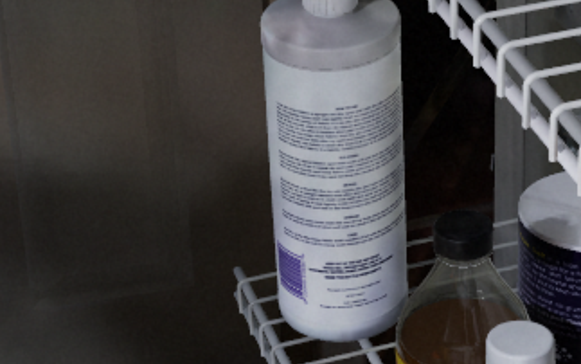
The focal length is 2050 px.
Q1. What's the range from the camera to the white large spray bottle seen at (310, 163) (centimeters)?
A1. 119

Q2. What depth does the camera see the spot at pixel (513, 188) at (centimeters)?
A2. 172

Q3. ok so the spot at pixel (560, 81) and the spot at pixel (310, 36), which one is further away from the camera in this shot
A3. spot at pixel (560, 81)

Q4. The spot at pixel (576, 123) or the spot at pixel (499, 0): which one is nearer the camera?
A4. spot at pixel (576, 123)

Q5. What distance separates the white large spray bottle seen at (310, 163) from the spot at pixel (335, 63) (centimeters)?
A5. 7

